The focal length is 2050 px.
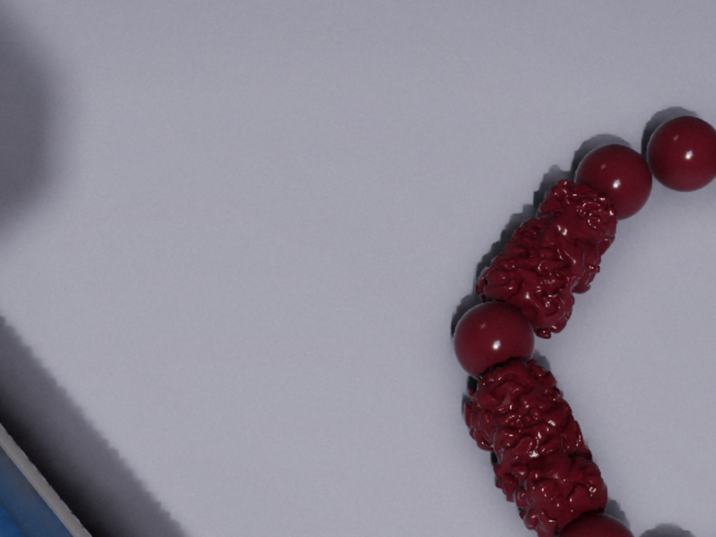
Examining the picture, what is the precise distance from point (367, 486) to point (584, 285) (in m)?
0.047

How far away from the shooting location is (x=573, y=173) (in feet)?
1.079

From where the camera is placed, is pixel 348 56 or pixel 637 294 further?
pixel 348 56

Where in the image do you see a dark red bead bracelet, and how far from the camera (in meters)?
(512, 381), 0.292 meters

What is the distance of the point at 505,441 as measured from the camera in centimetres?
28.9

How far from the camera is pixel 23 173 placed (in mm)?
326

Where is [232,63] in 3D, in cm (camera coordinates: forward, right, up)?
(34.1, -2.1, 3.4)

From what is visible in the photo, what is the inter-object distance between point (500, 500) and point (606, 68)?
8.5cm

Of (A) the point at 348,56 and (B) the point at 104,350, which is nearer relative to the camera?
(B) the point at 104,350

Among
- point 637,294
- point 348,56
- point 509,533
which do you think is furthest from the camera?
point 348,56

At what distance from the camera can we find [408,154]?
330 millimetres

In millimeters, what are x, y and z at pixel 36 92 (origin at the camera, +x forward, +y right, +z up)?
(336, -53, 29)

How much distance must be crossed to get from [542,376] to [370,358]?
28 millimetres

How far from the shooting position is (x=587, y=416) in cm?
30.3

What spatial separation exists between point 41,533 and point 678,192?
4.61 inches

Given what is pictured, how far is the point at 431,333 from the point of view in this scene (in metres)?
0.310

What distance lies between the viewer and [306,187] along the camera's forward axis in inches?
12.83

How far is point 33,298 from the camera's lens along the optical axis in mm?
312
